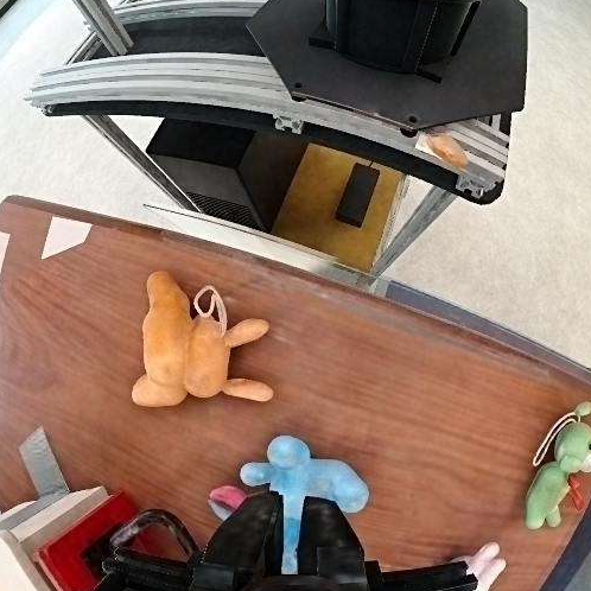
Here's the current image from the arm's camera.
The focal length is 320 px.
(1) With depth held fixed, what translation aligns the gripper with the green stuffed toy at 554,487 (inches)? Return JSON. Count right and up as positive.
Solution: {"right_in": 6.3, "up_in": -1.1}
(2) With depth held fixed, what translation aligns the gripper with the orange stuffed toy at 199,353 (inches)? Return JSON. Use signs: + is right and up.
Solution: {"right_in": -1.9, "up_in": 2.3}
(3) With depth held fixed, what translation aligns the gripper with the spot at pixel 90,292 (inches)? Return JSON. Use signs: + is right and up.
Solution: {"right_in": -5.6, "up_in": 3.8}
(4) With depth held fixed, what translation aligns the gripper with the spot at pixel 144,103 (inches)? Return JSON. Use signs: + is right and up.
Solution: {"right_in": -5.5, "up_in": 10.5}
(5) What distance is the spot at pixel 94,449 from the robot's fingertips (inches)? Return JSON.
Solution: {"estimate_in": 6.4}
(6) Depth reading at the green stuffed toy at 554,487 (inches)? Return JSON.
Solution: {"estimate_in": 5.9}
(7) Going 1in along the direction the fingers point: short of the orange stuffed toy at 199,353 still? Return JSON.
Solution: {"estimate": true}
